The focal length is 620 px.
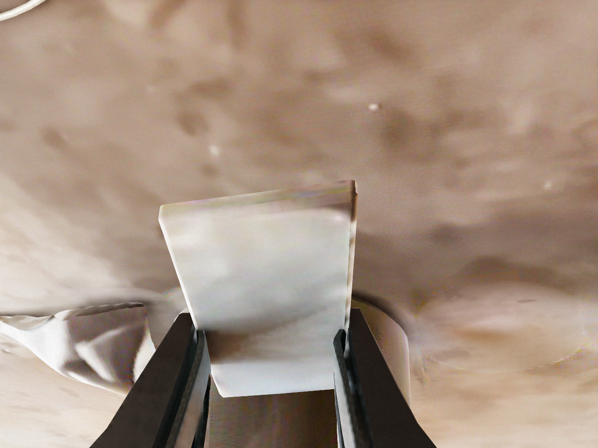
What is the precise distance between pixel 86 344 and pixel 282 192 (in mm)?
227

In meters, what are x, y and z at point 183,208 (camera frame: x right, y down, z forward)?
(-0.016, -0.002, 0.084)

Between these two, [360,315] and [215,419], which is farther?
[215,419]

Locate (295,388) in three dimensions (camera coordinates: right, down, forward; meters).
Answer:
(-0.001, 0.038, 0.142)

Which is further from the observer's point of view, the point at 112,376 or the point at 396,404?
the point at 112,376

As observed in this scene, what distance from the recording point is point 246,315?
108mm

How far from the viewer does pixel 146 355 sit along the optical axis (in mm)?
284

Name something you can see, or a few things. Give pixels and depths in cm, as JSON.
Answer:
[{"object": "pale grey rectangular slab", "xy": [294, 281], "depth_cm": 9.7}, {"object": "thin curved wire", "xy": [24, 7], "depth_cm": 14.7}, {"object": "grey rag", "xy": [111, 356], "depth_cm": 28.3}]

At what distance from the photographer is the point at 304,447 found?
21.6 cm

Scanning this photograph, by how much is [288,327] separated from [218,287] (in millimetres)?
19

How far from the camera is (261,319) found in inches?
4.31

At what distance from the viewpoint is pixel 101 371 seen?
0.938 feet

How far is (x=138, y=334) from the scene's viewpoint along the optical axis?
27.8cm

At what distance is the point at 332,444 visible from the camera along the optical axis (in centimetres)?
21.9

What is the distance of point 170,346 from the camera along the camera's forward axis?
0.356 feet

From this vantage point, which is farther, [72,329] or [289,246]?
[72,329]

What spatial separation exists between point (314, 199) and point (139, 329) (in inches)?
8.51
